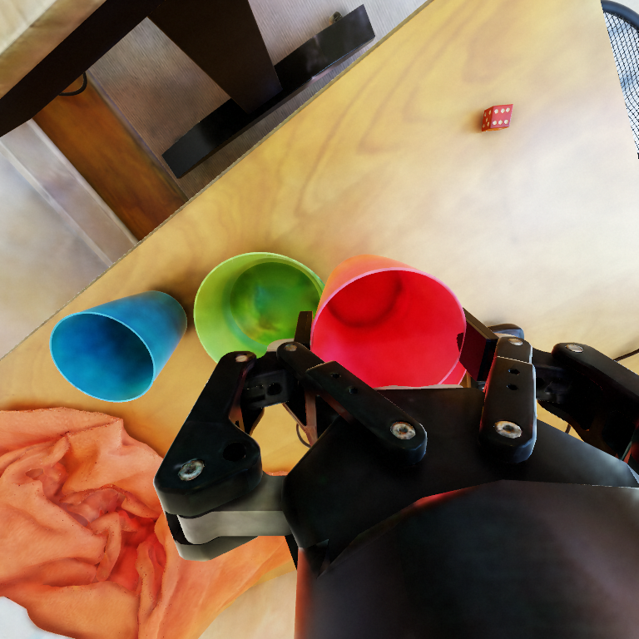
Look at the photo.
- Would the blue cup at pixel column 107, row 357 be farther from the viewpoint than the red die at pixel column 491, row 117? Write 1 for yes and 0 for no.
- 1
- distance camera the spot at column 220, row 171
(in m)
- Around 0.935 meters
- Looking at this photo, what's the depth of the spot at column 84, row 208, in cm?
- Around 90.3 centimeters
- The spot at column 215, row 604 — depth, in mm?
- Around 347 millimeters
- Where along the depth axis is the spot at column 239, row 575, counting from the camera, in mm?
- Around 369 millimeters
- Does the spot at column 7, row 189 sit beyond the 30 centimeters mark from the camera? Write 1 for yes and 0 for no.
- 1
